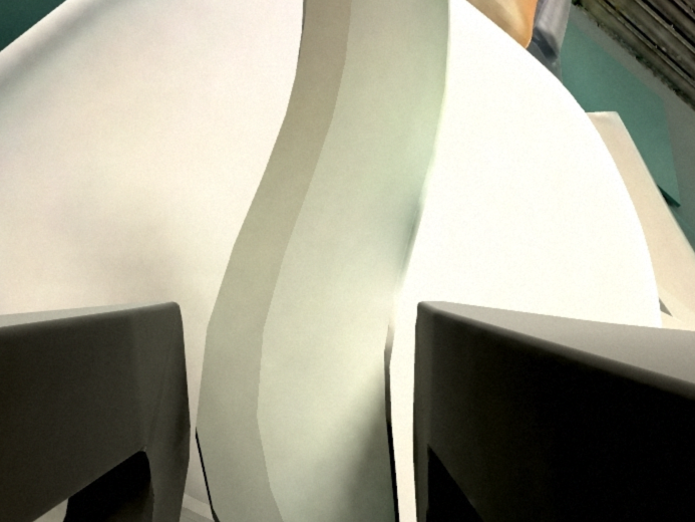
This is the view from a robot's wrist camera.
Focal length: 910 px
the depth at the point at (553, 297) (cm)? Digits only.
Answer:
20.5
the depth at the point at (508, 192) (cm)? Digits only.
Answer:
21.8
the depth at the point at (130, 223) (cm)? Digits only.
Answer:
15.3
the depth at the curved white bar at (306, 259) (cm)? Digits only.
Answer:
7.8
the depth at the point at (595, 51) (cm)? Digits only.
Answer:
84.4
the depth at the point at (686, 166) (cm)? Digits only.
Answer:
81.6
